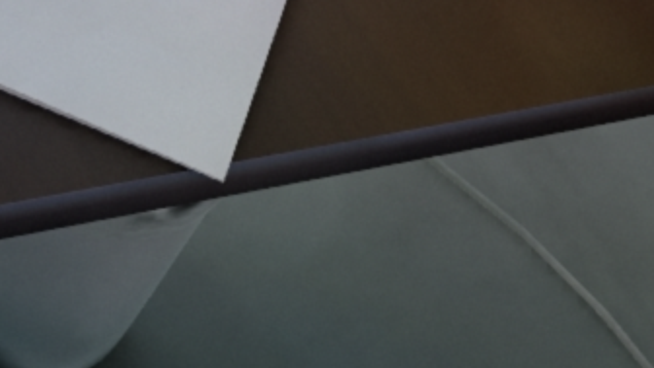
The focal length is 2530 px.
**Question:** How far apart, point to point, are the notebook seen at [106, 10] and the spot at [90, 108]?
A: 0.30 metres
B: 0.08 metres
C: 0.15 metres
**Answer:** B

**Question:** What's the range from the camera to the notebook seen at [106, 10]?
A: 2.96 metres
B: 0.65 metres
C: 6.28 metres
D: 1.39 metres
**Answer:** D

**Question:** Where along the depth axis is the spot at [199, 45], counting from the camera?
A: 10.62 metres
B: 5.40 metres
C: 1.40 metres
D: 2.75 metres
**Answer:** C

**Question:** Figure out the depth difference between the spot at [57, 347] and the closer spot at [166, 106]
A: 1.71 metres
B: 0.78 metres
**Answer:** B

